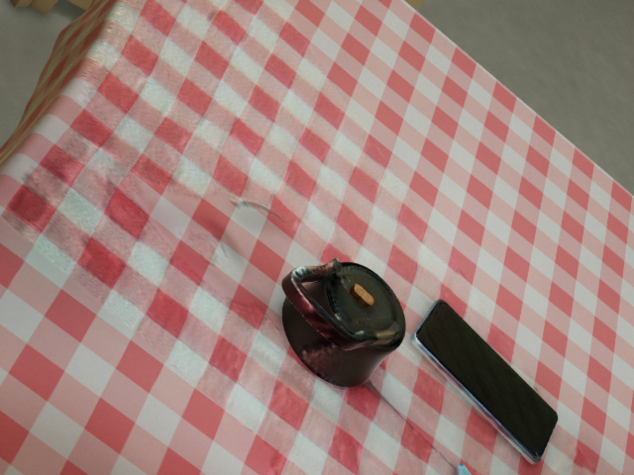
Of the black bottle lid at column 345, row 332 and the black smartphone at column 448, row 334, the lower depth value goes to the black bottle lid.
The distance from the camera to the surface at column 260, row 36 comes out to 4.5ft.
The distance between the lens and the surface at column 336, row 52 is 4.7ft.
Looking through the camera, the surface at column 145, row 159 is about 3.8ft away.
The distance from the camera to the surface at column 290, row 295 comes out to 3.6ft.
The distance between the lens and the surface at column 83, row 26 is 4.3ft.
Looking through the camera, the surface at column 562, row 417 is about 4.4ft away.
